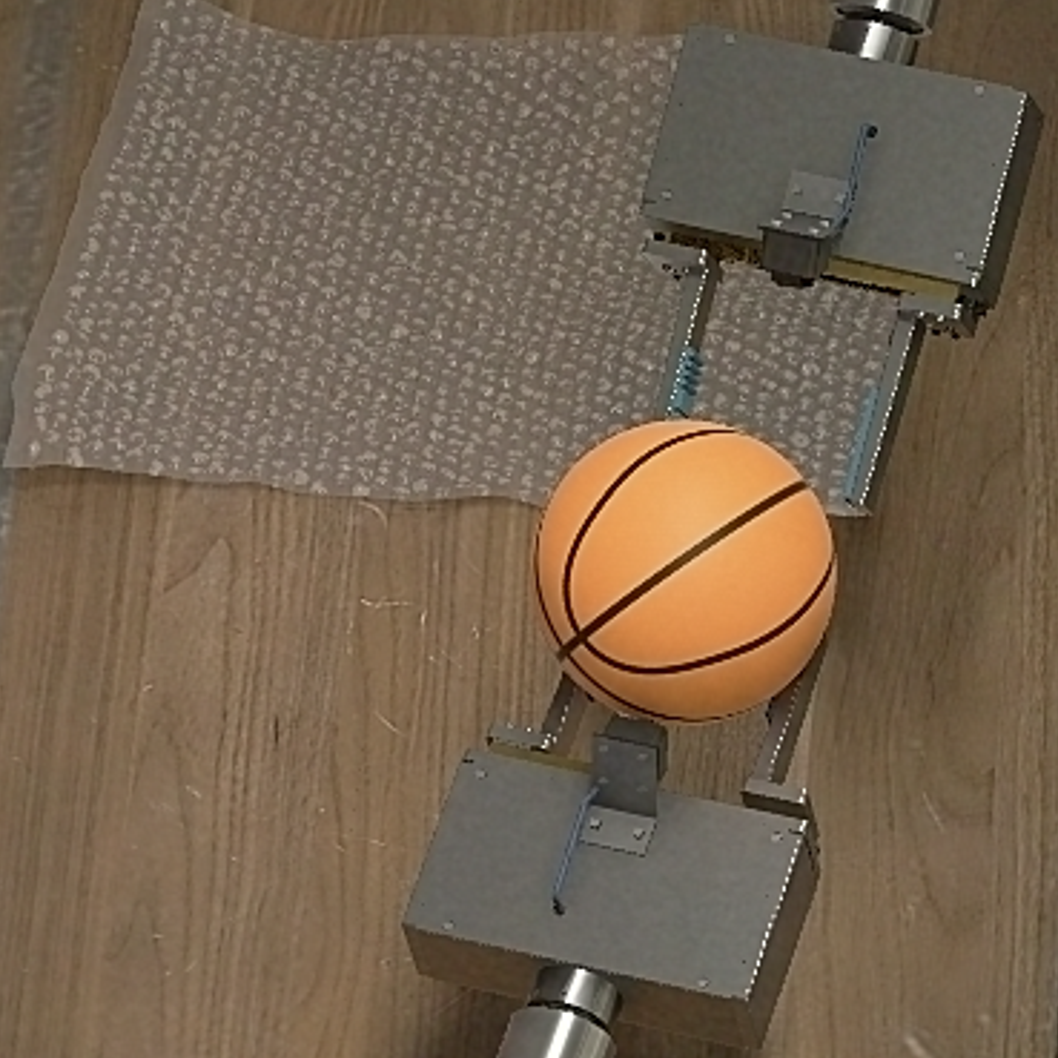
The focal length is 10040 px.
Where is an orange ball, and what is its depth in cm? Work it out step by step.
Pixel: (709, 520)
Edge pixels: (530, 573), (837, 573)
Apparent size = 837 - 530 = 307 px
True size ≈ 12.0 cm
Distance = focal length * true size / apparent size = 10040 * 12.0 / 307 = 392.4 cm
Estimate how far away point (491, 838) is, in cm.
396.6
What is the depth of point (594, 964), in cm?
393.0
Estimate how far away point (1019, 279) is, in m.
4.441
